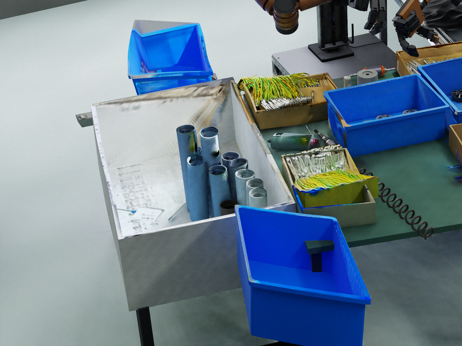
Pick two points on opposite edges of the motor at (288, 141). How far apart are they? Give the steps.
Real span ≈ 21.4 cm
Endpoints: (267, 140), (320, 143)
Apparent span = √((320 - 267)² + (143 - 140)²) = 53 px
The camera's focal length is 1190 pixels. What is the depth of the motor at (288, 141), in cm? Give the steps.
Distance from the camera = focal length · real span / apparent span = 1190 · 21.4 / 53 = 480.5 cm
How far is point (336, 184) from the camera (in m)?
4.18
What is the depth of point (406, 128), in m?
4.53
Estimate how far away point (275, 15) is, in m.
4.89
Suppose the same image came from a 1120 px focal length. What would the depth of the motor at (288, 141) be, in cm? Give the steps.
Distance from the camera = focal length · real span / apparent span = 1120 · 21.4 / 53 = 452.2 cm
